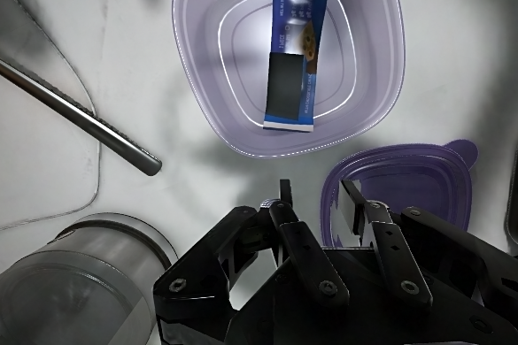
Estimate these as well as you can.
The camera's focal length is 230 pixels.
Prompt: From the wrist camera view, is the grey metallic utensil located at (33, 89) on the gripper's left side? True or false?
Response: true

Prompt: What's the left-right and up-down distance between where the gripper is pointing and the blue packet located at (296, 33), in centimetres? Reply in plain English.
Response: Lining up the fingers on the blue packet located at (296, 33) means moving them 1 cm to the left and 12 cm up.

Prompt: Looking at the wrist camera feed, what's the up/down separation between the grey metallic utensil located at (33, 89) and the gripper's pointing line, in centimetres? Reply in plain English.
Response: For the arm to point straight at the grey metallic utensil located at (33, 89), its up/down shift in the gripper's own frame is 7 cm up.

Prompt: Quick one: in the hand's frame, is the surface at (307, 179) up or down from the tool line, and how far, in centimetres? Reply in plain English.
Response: The gripper's vertical error to the surface at (307, 179), expressed in its own frame, is 3 cm down.

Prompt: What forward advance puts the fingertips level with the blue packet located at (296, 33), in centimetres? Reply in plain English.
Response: Ignoring sideways offset, the blue packet located at (296, 33) is ahead of the fingertips along the approach axis by 7 cm.

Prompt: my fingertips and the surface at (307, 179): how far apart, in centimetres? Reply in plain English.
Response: Right now, the surface at (307, 179) is 9 cm from the gripper tips.

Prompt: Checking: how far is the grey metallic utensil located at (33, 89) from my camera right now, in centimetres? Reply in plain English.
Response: In camera coordinates, the grey metallic utensil located at (33, 89) has a depth of 22 cm.

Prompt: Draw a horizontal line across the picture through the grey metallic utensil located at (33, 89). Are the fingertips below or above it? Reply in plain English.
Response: The fingertips appear below the grey metallic utensil located at (33, 89) in the picture.

